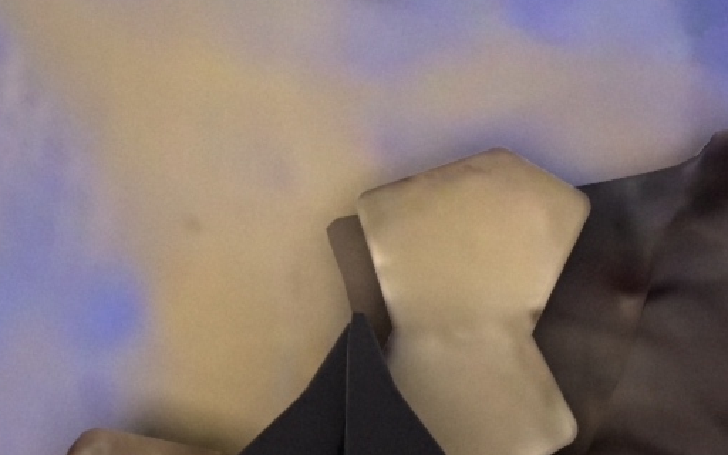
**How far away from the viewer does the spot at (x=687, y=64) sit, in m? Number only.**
0.129

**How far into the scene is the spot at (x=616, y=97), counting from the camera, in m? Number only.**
0.130

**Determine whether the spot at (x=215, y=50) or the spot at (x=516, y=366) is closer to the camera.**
spot at (x=516, y=366)

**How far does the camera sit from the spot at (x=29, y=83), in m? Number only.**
0.138

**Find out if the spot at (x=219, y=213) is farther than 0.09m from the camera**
Yep.

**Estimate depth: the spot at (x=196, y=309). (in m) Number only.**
0.131

